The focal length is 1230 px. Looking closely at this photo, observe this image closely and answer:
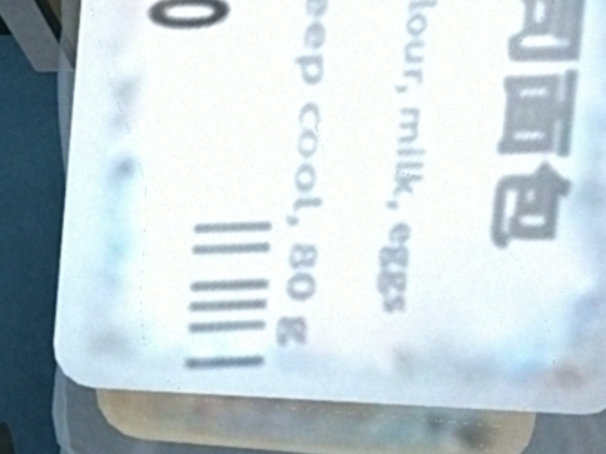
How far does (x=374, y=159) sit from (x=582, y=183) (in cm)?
2.6

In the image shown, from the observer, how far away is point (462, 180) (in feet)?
0.49

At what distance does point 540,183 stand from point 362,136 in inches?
0.88

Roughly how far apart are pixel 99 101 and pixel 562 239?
0.190ft

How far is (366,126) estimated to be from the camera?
0.15 meters

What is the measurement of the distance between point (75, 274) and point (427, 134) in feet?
0.15

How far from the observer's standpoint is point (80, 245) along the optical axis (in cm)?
14.8

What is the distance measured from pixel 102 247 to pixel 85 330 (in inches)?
0.41

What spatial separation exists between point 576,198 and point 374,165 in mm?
25

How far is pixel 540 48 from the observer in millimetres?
148

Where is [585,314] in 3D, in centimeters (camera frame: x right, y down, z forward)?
(3.5, 1.1, 15.1)

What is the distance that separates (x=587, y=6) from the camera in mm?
148

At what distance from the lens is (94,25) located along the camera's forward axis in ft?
0.48

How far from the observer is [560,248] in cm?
15.0

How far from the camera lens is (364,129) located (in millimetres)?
148

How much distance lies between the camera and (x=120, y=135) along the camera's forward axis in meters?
0.15

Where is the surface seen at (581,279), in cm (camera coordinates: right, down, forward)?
(3.4, 0.6, 15.0)

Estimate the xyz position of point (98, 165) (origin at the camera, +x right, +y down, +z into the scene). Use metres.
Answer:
(-0.024, -0.007, 0.147)
